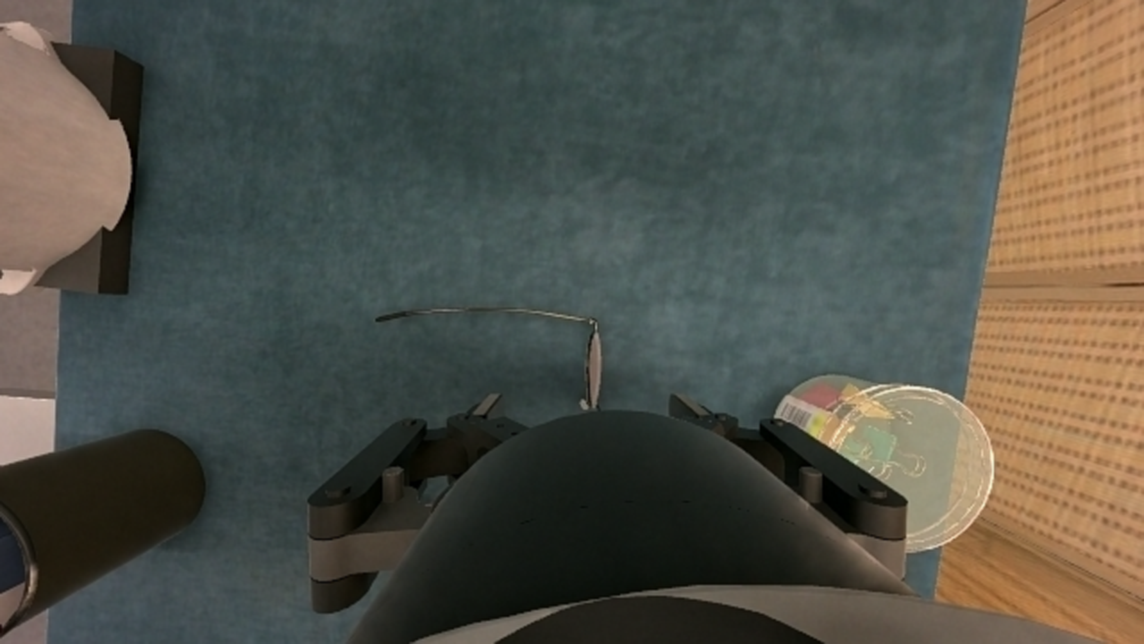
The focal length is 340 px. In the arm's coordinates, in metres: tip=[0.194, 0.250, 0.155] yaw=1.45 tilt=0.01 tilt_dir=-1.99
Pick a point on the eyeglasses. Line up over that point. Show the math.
Eyeglasses: pixel (592, 371)
Going straight down, the gripper lands at: (582, 379)
Offset right in the image ≈ 0.004 m
Offset up in the image ≈ 0.014 m
Image right, in the arm's axes = (cos(yaw), sin(yaw)) = (cos(1.45), sin(1.45)) = (0.121, 0.993)
Image up, in the arm's axes = (-sin(yaw), cos(yaw)) = (-0.993, 0.121)
Move = offset right × image right + offset up × image up = 0.004 × (0.121, 0.993) + 0.014 × (-0.993, 0.121) = (-0.013, 0.006) m
Target = tip + move = (0.194, 0.250) + (-0.013, 0.006) = (0.181, 0.256) m
Length of the move = √((-0.013)² + 0.006²) = 0.014 m
Lined up before moving (within 0.02 m)? 0.014 < 0.02, so yes
